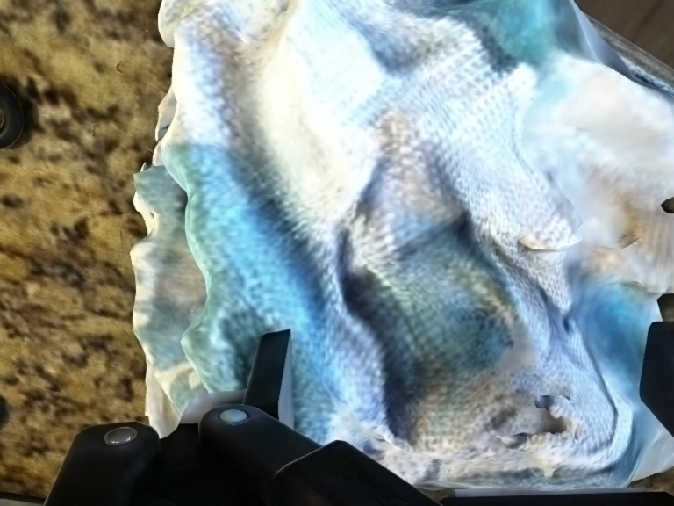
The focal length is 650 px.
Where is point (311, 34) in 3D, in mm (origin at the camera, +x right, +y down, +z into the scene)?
(-6, -49, 146)

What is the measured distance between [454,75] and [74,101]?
12.0 cm

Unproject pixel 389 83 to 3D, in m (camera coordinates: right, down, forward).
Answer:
(0.013, -0.041, 0.155)

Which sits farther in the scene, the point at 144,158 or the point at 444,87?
the point at 144,158

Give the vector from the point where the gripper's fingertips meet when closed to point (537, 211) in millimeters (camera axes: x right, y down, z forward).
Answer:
(22, -33, 4)

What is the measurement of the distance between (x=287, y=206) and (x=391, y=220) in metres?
0.025

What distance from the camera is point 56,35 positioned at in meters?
0.194

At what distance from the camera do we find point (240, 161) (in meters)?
0.150

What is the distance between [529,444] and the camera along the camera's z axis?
0.172 meters

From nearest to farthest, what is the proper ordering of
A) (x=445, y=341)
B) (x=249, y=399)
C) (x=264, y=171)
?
(x=249, y=399) → (x=264, y=171) → (x=445, y=341)

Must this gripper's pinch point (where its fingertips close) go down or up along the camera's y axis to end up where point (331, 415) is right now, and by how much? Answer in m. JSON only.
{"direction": "down", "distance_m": 0.019}

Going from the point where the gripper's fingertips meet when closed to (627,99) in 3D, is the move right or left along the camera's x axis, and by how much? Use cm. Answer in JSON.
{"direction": "right", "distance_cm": 4.5}

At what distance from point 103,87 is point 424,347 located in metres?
0.126

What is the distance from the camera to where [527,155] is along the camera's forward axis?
0.581 feet

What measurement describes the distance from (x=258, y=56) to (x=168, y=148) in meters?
0.031

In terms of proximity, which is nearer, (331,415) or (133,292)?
(331,415)

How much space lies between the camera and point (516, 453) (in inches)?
7.29

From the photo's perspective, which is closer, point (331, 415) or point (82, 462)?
point (82, 462)

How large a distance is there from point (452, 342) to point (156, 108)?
116mm

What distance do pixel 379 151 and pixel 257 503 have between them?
0.251 feet

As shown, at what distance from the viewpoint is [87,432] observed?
0.108 meters

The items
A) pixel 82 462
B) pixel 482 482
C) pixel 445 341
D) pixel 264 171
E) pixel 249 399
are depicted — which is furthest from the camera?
pixel 482 482

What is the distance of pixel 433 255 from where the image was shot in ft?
0.537

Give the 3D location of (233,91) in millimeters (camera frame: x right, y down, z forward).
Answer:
(-24, -38, 152)

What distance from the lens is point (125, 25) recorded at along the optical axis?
193 millimetres

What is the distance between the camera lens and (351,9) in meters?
0.160

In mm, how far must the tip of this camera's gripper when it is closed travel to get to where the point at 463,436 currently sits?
29
